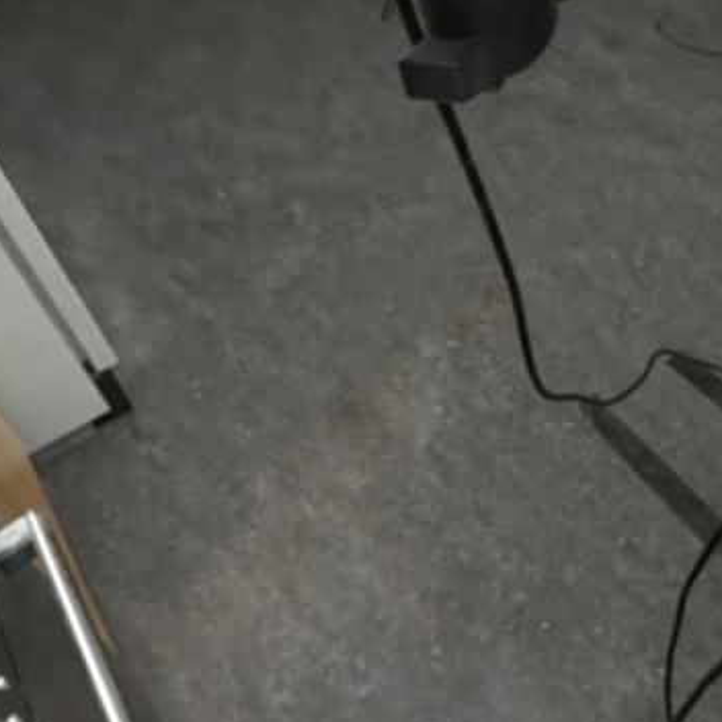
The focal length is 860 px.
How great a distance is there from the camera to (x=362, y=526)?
1.426m

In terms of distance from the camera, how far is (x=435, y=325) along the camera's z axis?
1.693m

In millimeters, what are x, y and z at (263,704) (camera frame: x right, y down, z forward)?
(-120, 464, 1274)

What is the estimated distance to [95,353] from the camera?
5.155 ft

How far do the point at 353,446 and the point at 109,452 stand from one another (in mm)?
444

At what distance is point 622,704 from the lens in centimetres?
114.2

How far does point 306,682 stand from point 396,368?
0.578 meters

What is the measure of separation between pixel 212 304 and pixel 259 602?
2.325 ft

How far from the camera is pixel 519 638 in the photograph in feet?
4.059

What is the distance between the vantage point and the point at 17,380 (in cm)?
152.8

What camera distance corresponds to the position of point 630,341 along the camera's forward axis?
155.1cm

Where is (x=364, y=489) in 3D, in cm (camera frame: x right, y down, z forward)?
(1.5, 20.8, 147.3)

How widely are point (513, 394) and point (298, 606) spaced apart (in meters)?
0.498

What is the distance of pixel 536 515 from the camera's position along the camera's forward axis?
4.460 feet

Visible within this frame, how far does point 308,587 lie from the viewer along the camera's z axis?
1.377 meters

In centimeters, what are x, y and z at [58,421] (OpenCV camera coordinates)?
(-50.3, 9.5, 161.6)
